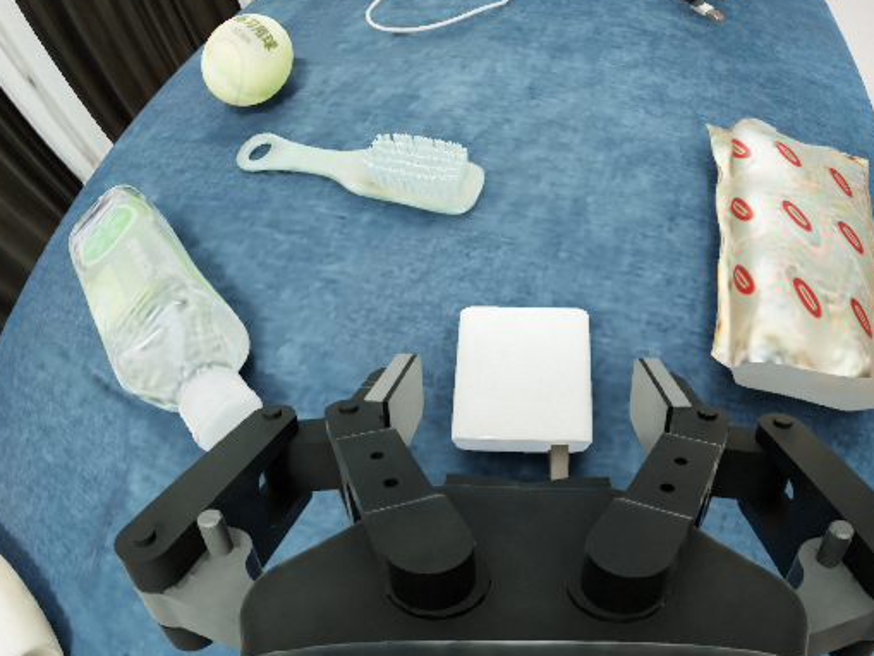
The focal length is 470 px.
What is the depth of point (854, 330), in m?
0.15
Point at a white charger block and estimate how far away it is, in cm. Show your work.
Position in the image: (498, 351)
Edge pixels: (521, 307), (521, 451)
Size in pixels = 451 - 307 = 144 px
Physical size ~ 5.4 cm
Distance = focal length * physical size / size in pixels = 470 * 5.4 / 144 = 17.6 cm
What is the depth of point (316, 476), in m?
0.10
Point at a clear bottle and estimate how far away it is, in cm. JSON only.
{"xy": [153, 280], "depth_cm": 15.7}
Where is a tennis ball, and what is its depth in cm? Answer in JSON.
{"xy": [251, 60], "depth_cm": 23.9}
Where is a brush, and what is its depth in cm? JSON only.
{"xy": [424, 169], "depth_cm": 21.9}
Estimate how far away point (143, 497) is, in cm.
17.0
